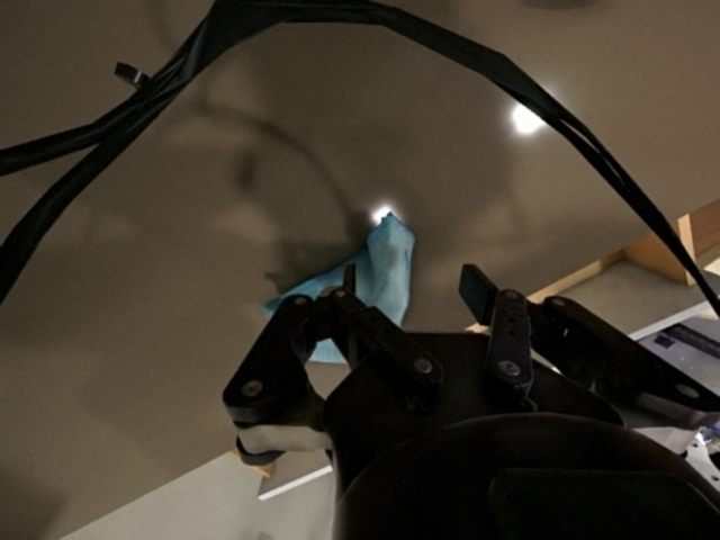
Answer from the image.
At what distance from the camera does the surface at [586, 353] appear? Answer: ~98 mm
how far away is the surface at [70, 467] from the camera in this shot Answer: ~412 mm
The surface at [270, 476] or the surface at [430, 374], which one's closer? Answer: the surface at [430, 374]
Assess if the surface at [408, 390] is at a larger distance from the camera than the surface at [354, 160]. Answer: no
